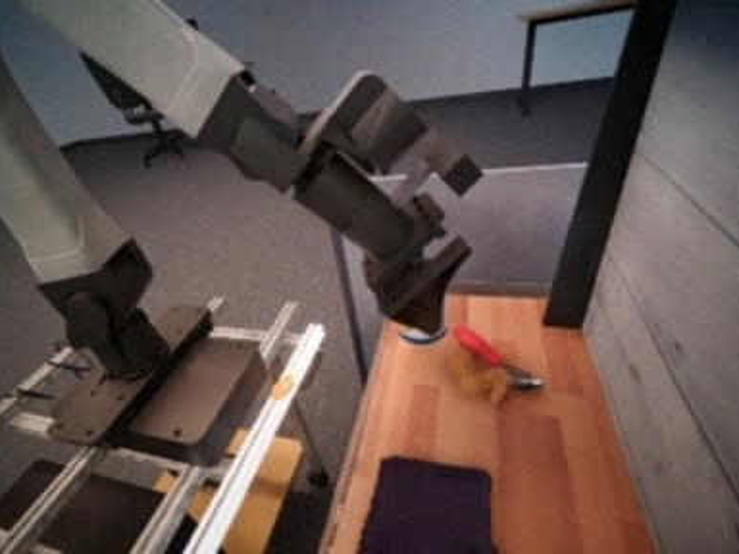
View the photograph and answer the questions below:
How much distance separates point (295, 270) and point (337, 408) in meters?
0.79

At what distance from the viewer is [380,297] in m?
0.34

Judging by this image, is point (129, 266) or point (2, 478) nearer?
point (129, 266)

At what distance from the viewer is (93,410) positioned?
0.35 meters

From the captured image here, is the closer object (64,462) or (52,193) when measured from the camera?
(52,193)

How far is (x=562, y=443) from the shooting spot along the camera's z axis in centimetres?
35.0

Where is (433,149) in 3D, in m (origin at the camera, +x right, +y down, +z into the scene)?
(0.057, -0.115, 0.320)

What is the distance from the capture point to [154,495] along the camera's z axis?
43.7cm

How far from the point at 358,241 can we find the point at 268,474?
61.2cm

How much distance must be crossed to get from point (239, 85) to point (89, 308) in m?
0.24

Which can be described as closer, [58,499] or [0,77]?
[0,77]

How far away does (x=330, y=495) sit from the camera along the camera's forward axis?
82.9cm

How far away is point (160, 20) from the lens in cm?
22.1

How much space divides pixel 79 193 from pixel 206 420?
245 millimetres

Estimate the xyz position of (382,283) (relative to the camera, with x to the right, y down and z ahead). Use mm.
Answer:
(11, 6, 342)

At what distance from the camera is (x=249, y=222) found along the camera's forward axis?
216.0cm

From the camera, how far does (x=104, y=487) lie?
0.45 meters
